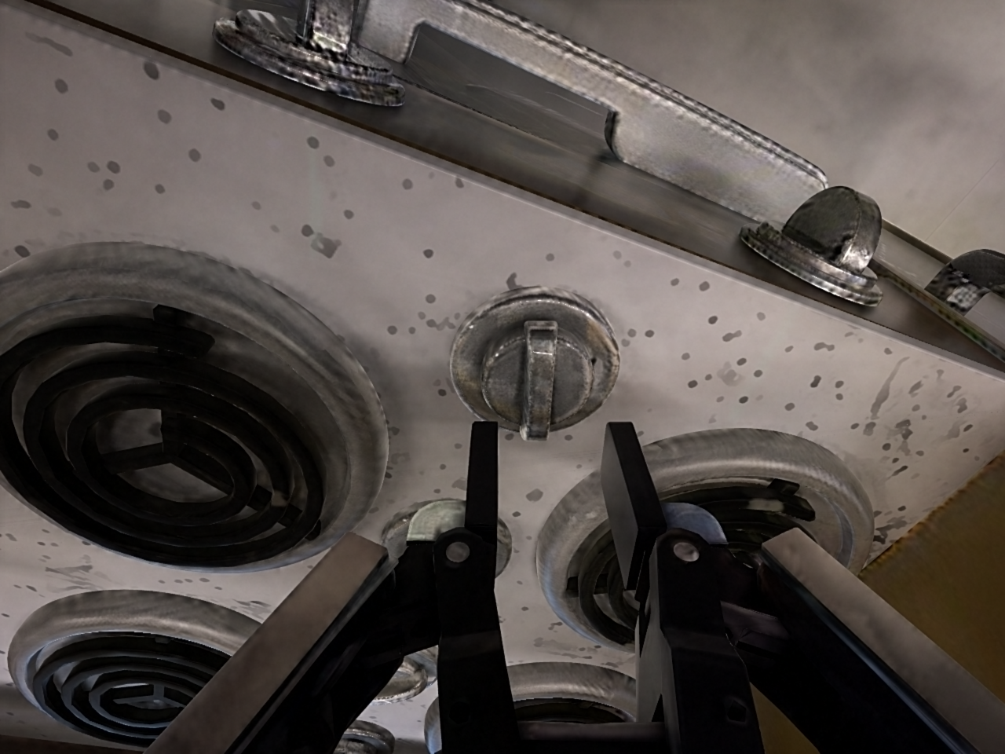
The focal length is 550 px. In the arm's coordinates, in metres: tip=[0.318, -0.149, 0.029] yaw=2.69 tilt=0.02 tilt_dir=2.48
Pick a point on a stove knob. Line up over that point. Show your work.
Stove knob: pixel (542, 364)
Spot straight below the gripper: (545, 404)
Error right in the picture ≈ -0.001 m
Error up in the picture ≈ 0.014 m
Picture right, in the arm's axes = (cos(yaw), sin(yaw)) = (cos(2.69), sin(2.69)) = (-0.900, 0.436)
Picture up, in the arm's axes = (-sin(yaw), cos(yaw)) = (-0.436, -0.900)
Move = error right × picture right + error up × picture up = -0.001 × (-0.900, 0.436) + 0.014 × (-0.436, -0.900) = (-0.005, -0.013) m
Goal = tip + move = (0.318, -0.149) + (-0.005, -0.013) = (0.313, -0.162) m
Length of the move = √((-0.005)² + (-0.013)²) = 0.014 m
Already lined up (within 0.02 m)? 0.014 < 0.02, so yes
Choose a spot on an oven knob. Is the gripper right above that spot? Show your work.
Oven knob: pixel (310, 34)
Spot straight below the gripper: (545, 404)
Error right in the picture ≈ -0.063 m
Error up in the picture ≈ 0.089 m
Picture right, in the arm's axes = (cos(yaw), sin(yaw)) = (cos(2.69), sin(2.69)) = (-0.900, 0.436)
Picture up, in the arm's axes = (-sin(yaw), cos(yaw)) = (-0.436, -0.900)
Move = error right × picture right + error up × picture up = -0.063 × (-0.900, 0.436) + 0.089 × (-0.436, -0.900) = (0.018, -0.108) m
Goal = tip + move = (0.318, -0.149) + (0.018, -0.108) = (0.336, -0.257) m
Length of the move = √(0.018² + (-0.108)²) = 0.109 m
Lined up (within 0.02 m)? 0.109 ≥ 0.02, so no
